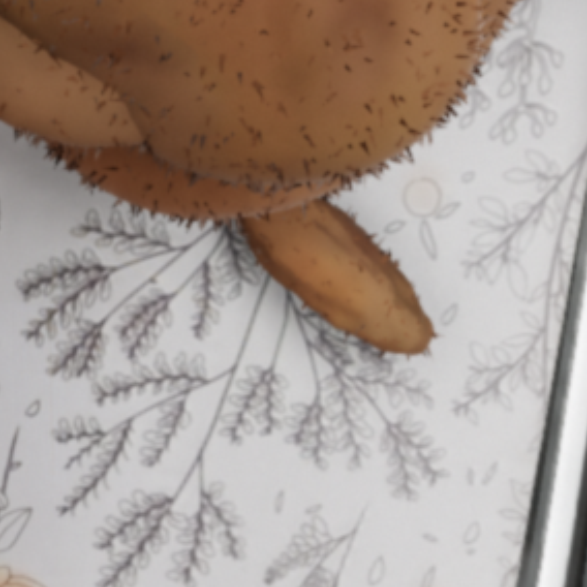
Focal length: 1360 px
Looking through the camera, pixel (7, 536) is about twelve inches away.
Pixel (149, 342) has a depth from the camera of twelve inches.
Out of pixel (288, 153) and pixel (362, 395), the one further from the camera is pixel (362, 395).
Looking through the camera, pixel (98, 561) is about thirteen inches away.
